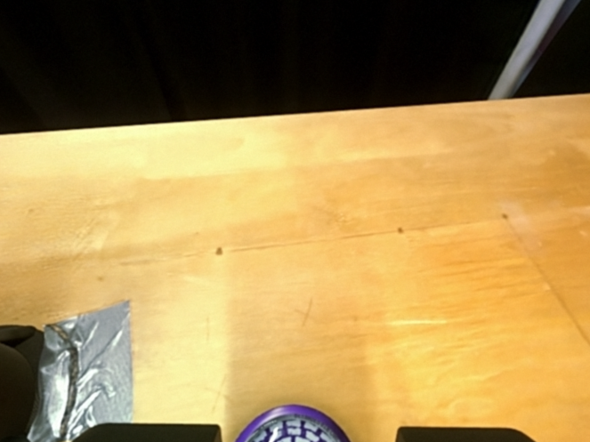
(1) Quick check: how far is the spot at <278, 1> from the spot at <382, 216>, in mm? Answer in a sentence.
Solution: Going straight from the spot at <278, 1> to the spot at <382, 216> covers 404 millimeters.
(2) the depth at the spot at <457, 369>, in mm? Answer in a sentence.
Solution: The camera is separated from the spot at <457, 369> by 180 millimeters.
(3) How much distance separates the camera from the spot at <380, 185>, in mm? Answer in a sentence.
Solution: The spot at <380, 185> sits 266 millimeters from the camera.
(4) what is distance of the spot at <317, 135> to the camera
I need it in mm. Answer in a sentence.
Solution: Measured from the camera, the spot at <317, 135> is 303 millimeters away.
